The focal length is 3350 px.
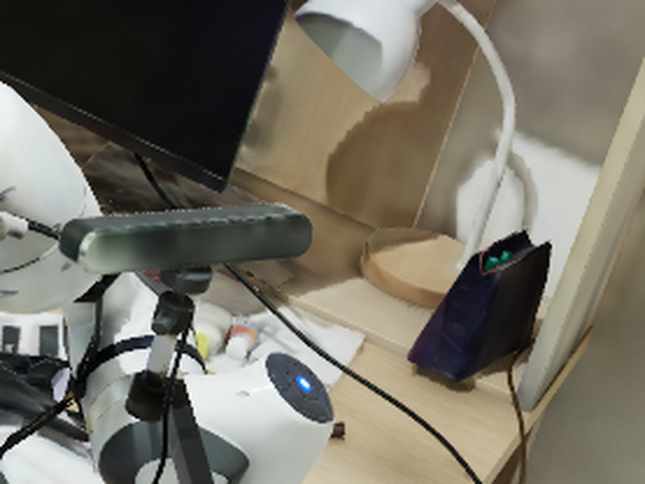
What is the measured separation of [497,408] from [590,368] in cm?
26.9

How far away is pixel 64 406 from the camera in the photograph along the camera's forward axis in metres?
2.519

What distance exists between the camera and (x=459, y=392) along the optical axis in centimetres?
322.7

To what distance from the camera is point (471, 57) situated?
335.8 centimetres

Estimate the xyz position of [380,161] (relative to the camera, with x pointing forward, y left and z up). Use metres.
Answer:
(3.429, -0.060, 0.082)

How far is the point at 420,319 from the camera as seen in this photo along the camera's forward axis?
3.309 m

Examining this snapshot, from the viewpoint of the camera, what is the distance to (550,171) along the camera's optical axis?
3405 mm

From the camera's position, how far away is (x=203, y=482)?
2.110m

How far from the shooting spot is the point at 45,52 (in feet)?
10.169

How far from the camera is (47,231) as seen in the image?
2252mm

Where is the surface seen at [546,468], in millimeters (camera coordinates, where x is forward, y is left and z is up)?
(3522, -235, -239)
